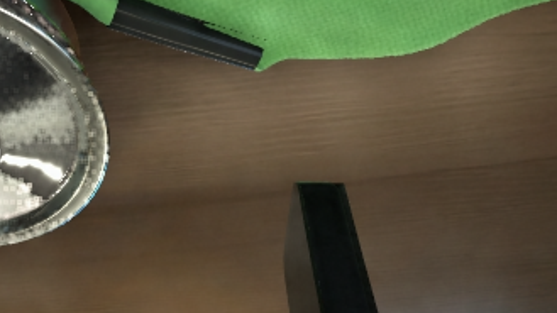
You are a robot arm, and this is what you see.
From where the picture was taken, the surface at column 352, row 5 is about 19.3 cm away.
The depth of the surface at column 424, row 16 is 20.2 cm.
The range from the camera to the surface at column 361, row 129 is 24.1 cm.
